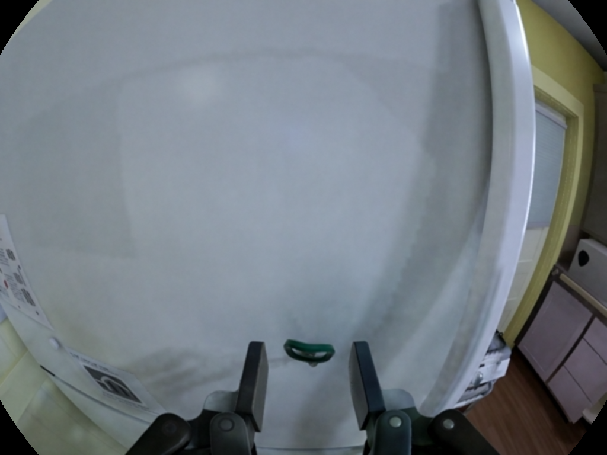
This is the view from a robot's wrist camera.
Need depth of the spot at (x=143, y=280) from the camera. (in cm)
Around 12.5 cm.
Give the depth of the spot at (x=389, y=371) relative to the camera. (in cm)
Around 15.8 cm.
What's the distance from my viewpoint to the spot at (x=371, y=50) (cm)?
Around 8.3 cm.
